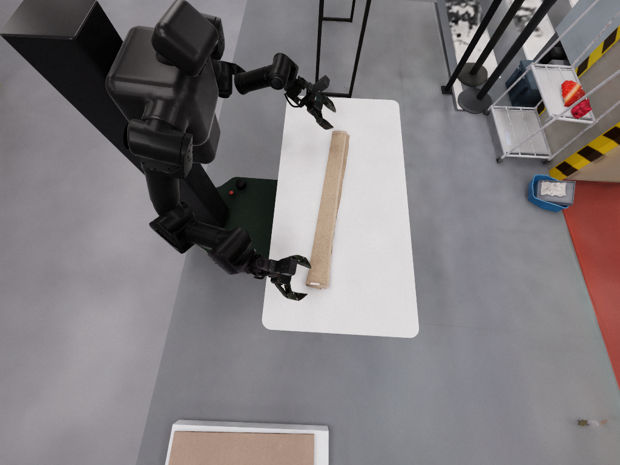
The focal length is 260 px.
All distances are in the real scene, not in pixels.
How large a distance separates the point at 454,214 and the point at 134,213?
8.134ft

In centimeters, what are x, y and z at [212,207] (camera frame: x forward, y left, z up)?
(143.3, 53.0, 13.4)

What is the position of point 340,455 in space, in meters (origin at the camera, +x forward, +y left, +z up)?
(1.493, -0.174, -1.267)

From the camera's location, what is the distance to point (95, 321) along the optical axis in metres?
1.733

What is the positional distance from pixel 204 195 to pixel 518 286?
2.149 m

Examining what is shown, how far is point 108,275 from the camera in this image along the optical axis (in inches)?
72.60

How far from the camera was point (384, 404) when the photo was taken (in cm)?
158.5

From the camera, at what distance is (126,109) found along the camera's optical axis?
0.693 m

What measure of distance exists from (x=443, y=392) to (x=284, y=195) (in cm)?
154.1

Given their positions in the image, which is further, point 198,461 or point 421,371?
point 421,371

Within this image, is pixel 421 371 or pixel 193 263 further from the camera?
pixel 193 263

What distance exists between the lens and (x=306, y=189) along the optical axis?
1215mm

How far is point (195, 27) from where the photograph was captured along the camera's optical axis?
615 millimetres

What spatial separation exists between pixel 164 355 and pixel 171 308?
11.38 inches

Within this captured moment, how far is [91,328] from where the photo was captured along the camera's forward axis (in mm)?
1718

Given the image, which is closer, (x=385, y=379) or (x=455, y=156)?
(x=385, y=379)

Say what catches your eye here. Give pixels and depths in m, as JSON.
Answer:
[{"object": "long brown towel", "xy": [332, 189], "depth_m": 1.195}]

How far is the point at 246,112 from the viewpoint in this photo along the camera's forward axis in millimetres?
2399
